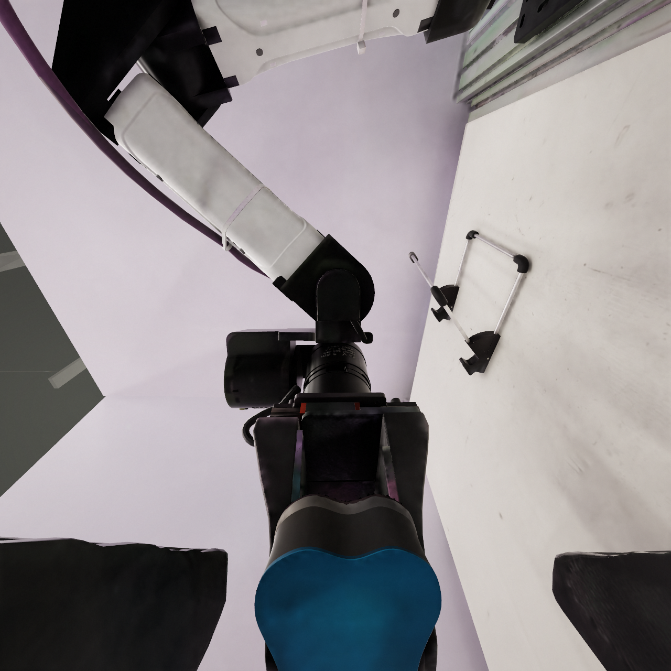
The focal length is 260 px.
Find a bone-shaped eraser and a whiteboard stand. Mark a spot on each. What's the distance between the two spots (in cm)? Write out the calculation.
Bone-shaped eraser: at (335, 582), depth ≈ 5.5 cm
Whiteboard stand: at (488, 341), depth ≈ 36.3 cm
Difference in the image plane ≈ 21.8 cm
Depth difference = 36.3 - 5.5 = 30.8 cm
Distance = sqrt(difference in the image plane^2 + depth difference^2) = sqrt(21.8^2 + 30.8^2) = 37.7 cm
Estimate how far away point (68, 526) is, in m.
0.548
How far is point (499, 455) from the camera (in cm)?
35.9
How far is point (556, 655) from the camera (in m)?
0.266
